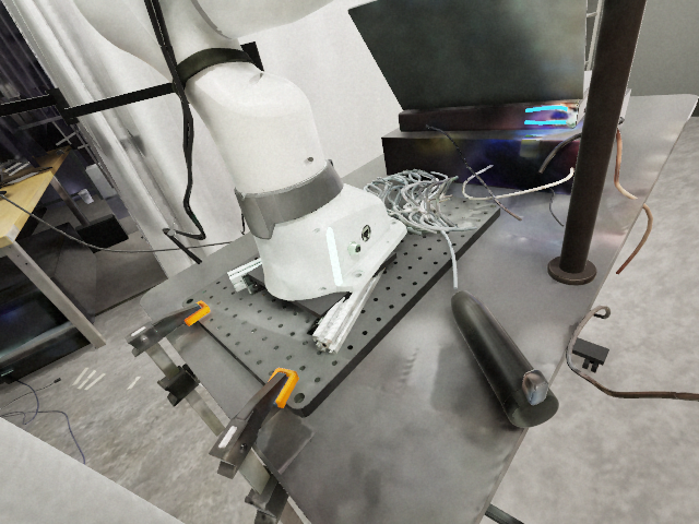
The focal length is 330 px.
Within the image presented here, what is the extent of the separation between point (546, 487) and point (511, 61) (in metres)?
1.141

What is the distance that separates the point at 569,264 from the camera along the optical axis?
393mm

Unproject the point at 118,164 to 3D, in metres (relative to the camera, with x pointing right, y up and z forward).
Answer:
(-1.168, 0.494, 1.669)

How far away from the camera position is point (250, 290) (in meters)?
0.491

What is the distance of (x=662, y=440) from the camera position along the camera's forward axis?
102.1 cm

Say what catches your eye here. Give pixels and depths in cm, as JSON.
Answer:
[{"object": "black cylinder", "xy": [526, 385], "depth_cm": 25.5}]

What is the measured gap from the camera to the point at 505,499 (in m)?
0.980

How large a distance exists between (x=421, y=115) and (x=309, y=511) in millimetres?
689

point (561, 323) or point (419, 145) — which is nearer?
point (561, 323)

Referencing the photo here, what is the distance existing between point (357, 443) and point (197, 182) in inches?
76.57

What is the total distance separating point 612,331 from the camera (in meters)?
1.372

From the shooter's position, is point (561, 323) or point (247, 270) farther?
point (247, 270)

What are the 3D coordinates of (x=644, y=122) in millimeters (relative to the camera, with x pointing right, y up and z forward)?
(655, 309, 732)

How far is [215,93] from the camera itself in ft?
0.984

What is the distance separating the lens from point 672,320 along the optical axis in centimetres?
135.7

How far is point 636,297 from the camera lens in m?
1.489

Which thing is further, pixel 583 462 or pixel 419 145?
pixel 583 462

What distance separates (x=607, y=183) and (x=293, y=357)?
1.929ft
